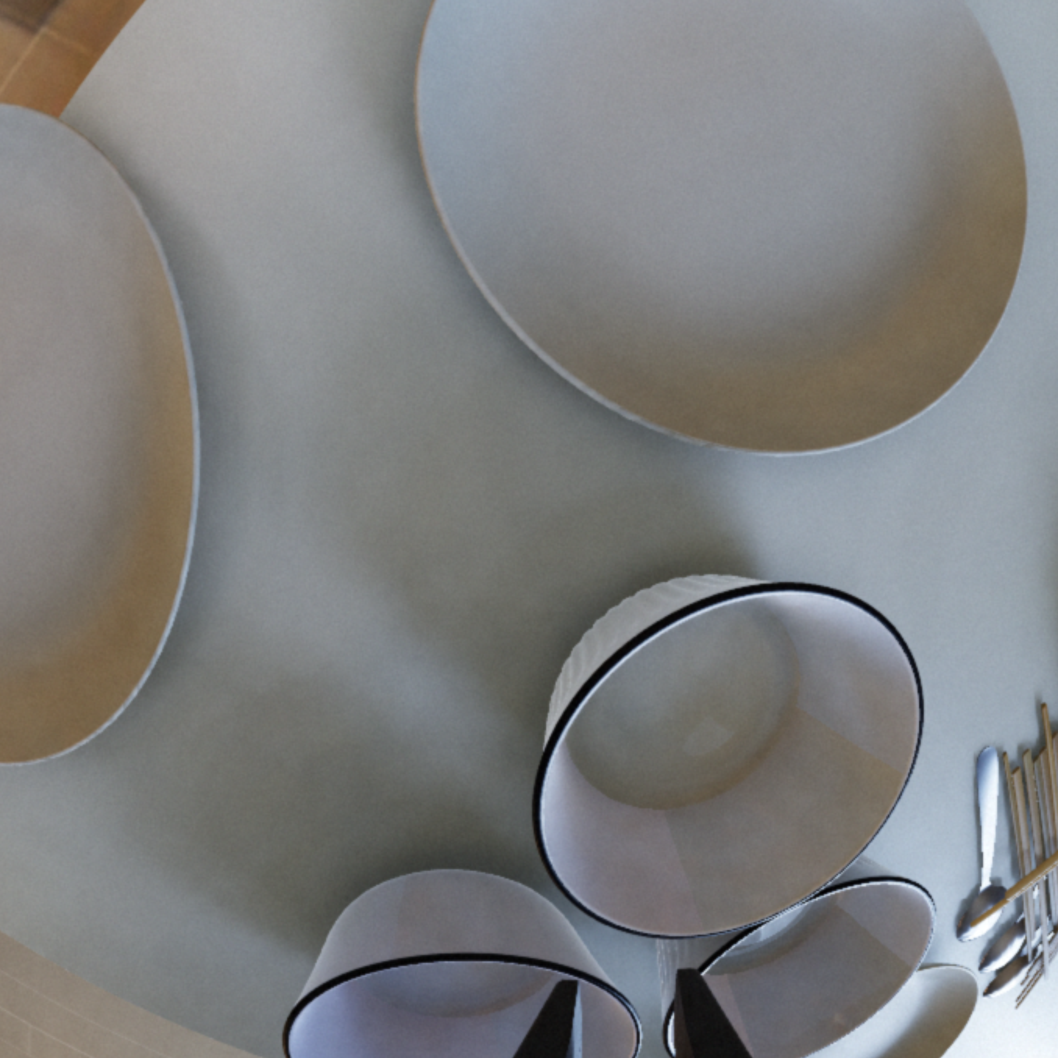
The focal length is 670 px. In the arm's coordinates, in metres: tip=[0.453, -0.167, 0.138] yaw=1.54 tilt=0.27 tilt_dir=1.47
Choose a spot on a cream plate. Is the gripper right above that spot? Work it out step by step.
Cream plate: at (712, 27)
Where the gripper would land: (551, 772)
Error right in the picture ≈ 0.059 m
Error up in the picture ≈ 0.206 m
Picture right, in the arm's axes = (cos(yaw), sin(yaw)) = (cos(1.54), sin(1.54)) = (0.031, 1.000)
Picture up, in the arm's axes = (-sin(yaw), cos(yaw)) = (-1.000, 0.031)
Move = error right · picture right + error up · picture up = 0.059 · (0.031, 1.000) + 0.206 · (-1.000, 0.031) = (-0.204, 0.065) m
New position = tip + move = (0.453, -0.167) + (-0.204, 0.065) = (0.249, -0.102) m
Length of the move = √((-0.204)² + 0.065²) = 0.214 m
Lined up (within 0.02 m)? 0.214 ≥ 0.02, so no
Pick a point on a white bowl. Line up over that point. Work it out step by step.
White bowl: at (715, 724)
Where the gripper would land: (551, 772)
Error right in the picture ≈ 0.063 m
Error up in the picture ≈ -0.020 m, after correcting for the viewing angle (in raw pixels, the point is above the landing spot)
Picture right, in the arm's axes = (cos(yaw), sin(yaw)) = (cos(1.54), sin(1.54)) = (0.031, 1.000)
Picture up, in the arm's axes = (-sin(yaw), cos(yaw)) = (-1.000, 0.031)
Move = error right · picture right + error up · picture up = 0.063 · (0.031, 1.000) + (-0.020) · (-1.000, 0.031) = (0.022, 0.062) m
New position = tip + move = (0.453, -0.167) + (0.022, 0.062) = (0.475, -0.105) m
Length of the move = √(0.022² + 0.062²) = 0.066 m
Lined up before the move (within 0.02 m)? 0.066 ≥ 0.02, so no
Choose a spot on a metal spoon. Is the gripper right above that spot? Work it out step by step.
Metal spoon: at (983, 896)
Where the gripper would land: (551, 772)
Error right in the picture ≈ 0.240 m
Error up in the picture ≈ -0.176 m
Picture right, in the arm's axes = (cos(yaw), sin(yaw)) = (cos(1.54), sin(1.54)) = (0.031, 1.000)
Picture up, in the arm's axes = (-sin(yaw), cos(yaw)) = (-1.000, 0.031)
Move = error right · picture right + error up · picture up = 0.240 · (0.031, 1.000) + (-0.176) · (-1.000, 0.031) = (0.183, 0.235) m
New position = tip + move = (0.453, -0.167) + (0.183, 0.235) = (0.636, 0.068) m
Length of the move = √(0.183² + 0.235²) = 0.298 m
Lined up (within 0.02 m)? 0.298 ≥ 0.02, so no
